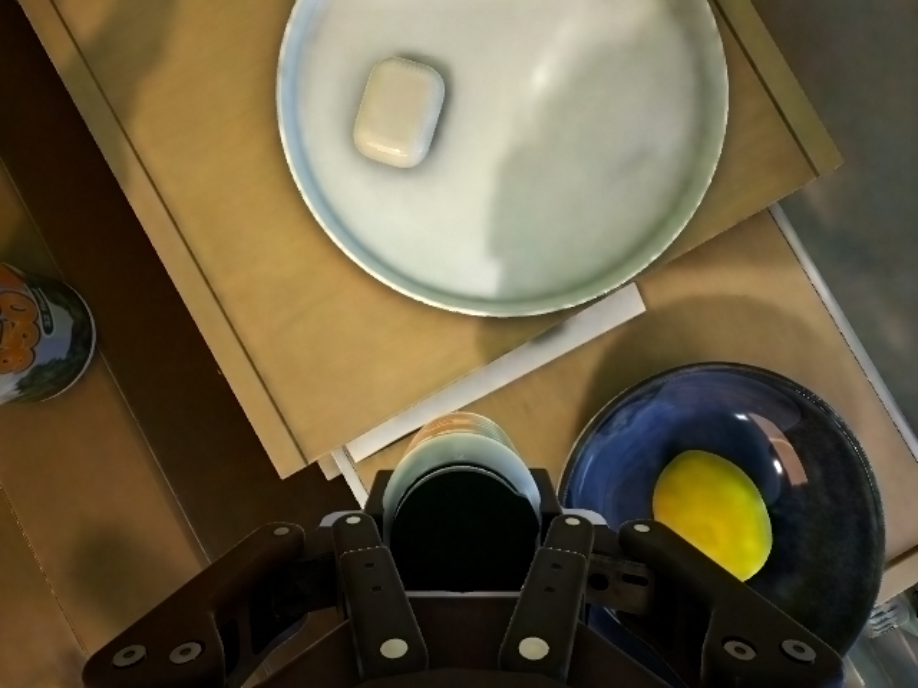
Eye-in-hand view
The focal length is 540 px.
The white earbud case seen at 392,135 width?
44 mm.
How far does the camera sit from the white earbud case seen at 392,135?
306 mm.
